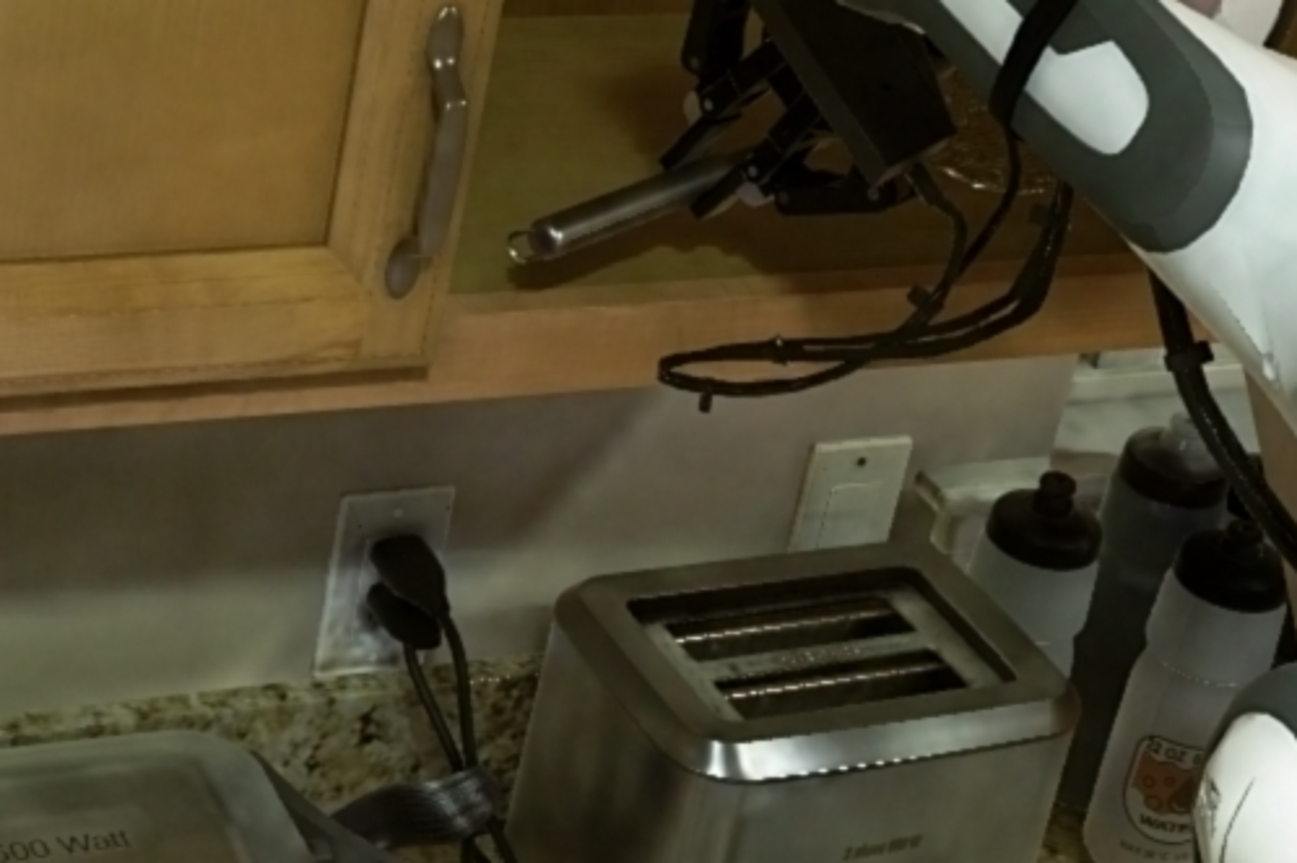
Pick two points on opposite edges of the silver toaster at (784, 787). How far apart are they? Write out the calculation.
Actual span ≈ 30.8 cm
Opposite edges: (507, 821), (1065, 754)
Apparent span = √((1065 − 507)² + (821 − 754)²) = 562 px
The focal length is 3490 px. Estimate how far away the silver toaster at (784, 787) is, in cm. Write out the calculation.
Distance = focal length × actual span / apparent span = 3490 × 30.8 / 562 = 191.3 cm
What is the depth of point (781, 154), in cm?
144.6
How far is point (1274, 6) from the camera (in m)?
1.225
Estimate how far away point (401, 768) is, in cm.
199.2
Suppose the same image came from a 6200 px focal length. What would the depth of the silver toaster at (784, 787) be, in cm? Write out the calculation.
Distance = focal length × actual span / apparent span = 6200 × 30.8 / 562 = 339.8 cm
